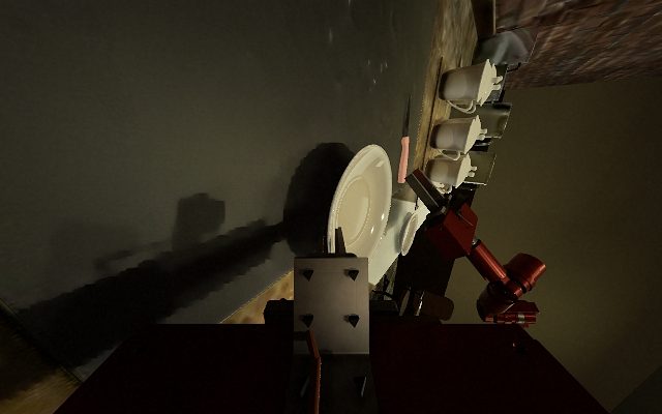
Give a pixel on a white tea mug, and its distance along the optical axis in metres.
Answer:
(455, 137), 0.553 metres

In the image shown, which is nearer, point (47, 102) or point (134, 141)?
point (47, 102)

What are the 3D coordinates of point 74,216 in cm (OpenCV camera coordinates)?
(-12.6, 0.5, 9.4)

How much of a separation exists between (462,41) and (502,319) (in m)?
0.91

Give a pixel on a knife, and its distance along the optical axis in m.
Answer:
(401, 173), 0.439 m

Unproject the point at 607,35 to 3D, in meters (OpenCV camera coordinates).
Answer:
(1.363, -0.843, 0.942)

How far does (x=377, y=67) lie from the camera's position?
10.71 inches

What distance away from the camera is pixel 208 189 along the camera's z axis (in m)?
0.14

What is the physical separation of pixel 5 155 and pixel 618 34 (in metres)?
1.93

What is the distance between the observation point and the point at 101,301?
108mm

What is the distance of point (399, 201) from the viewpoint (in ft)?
1.73

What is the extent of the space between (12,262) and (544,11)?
139.8 centimetres

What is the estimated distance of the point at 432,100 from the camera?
21.61 inches

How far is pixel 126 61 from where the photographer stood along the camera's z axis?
9.5cm

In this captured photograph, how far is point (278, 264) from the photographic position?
0.692 ft

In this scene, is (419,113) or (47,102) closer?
(47,102)

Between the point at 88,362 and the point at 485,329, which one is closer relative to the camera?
the point at 485,329

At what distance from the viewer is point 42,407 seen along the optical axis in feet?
0.34

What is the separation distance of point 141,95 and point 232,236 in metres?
0.10
